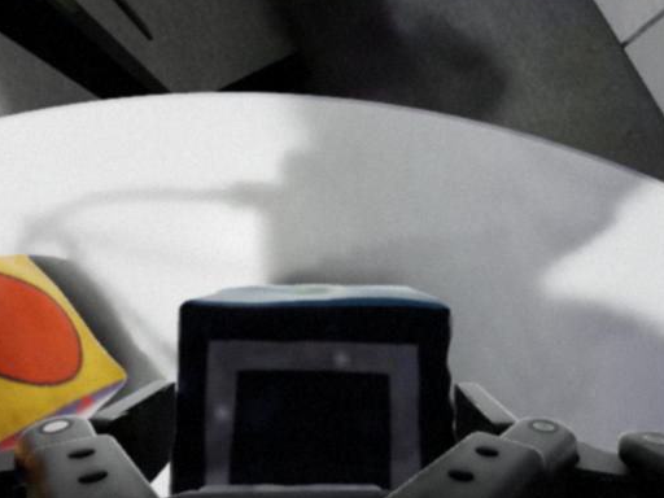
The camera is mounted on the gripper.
foreground pick, the spot at pixel x=365, y=389 vs the spot at pixel x=647, y=221: spot at pixel x=365, y=389
the spot at pixel x=437, y=189 distance from viewpoint (meters): 0.191
the spot at pixel x=507, y=346 z distance from camera (meters): 0.187
